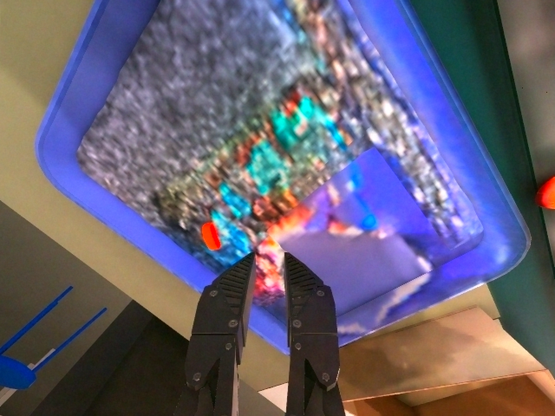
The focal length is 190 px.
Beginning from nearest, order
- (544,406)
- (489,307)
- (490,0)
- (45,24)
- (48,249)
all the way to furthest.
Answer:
(490,0), (45,24), (489,307), (544,406), (48,249)

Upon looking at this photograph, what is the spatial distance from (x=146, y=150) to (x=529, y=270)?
0.456m

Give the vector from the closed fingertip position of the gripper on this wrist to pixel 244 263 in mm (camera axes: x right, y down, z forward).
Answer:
(-20, -8, -19)

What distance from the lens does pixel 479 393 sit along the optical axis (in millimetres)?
329

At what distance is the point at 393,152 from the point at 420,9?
0.103 meters

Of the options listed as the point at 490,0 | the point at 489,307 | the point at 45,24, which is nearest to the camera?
the point at 490,0

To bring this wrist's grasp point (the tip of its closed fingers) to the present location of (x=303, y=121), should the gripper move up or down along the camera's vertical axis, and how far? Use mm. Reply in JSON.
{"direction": "up", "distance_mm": 129}

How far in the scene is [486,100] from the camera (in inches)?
6.50

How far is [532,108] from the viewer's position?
16.2 cm

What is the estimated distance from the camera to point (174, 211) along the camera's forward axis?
0.720 ft

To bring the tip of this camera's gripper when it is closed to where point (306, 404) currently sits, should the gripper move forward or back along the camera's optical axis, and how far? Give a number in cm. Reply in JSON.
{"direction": "back", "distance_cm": 9.6}

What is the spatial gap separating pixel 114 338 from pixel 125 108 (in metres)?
0.403

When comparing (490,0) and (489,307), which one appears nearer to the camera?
(490,0)

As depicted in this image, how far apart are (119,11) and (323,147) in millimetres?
182

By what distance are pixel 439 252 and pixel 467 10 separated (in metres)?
0.221

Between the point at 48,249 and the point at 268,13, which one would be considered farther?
the point at 48,249

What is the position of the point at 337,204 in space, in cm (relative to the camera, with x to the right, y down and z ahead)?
(6.6, -0.3, 21.0)

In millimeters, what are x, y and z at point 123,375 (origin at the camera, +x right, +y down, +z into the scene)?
(-216, 235, 270)

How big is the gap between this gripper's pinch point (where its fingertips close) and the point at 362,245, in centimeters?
12.2

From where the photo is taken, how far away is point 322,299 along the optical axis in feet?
0.394

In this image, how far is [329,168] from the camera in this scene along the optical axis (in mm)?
192

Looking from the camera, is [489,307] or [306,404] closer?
[306,404]

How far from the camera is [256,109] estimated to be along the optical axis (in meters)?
0.171

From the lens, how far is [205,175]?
198 mm

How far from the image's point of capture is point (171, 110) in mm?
175

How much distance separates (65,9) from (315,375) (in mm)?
312

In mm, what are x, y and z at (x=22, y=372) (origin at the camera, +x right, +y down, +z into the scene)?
(-1408, 909, 1066)
